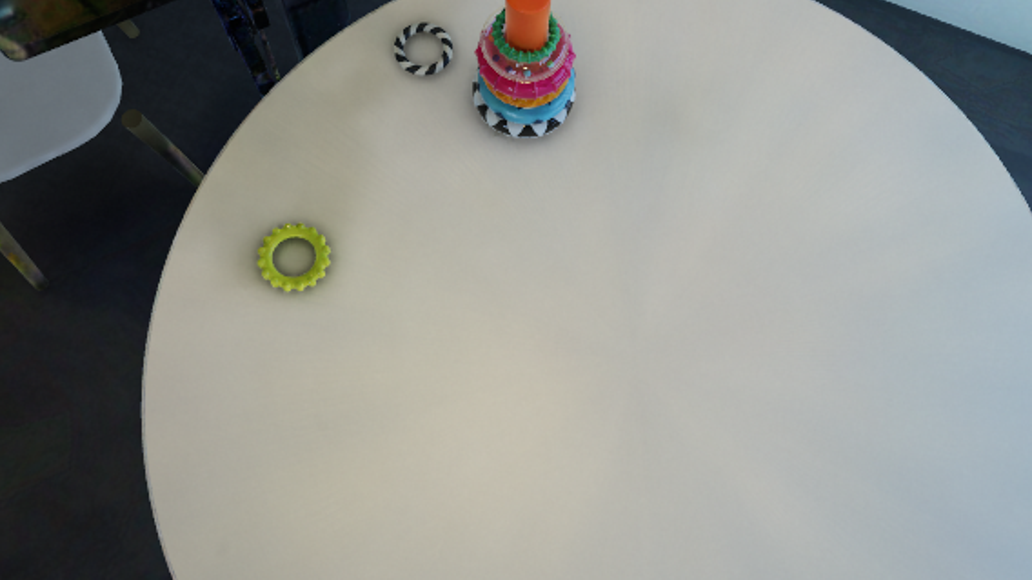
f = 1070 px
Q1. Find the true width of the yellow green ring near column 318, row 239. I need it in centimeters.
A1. 6.2 centimetres

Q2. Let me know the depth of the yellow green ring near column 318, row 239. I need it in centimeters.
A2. 103.3 centimetres

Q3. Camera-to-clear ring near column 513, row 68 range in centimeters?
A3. 99.1 centimetres

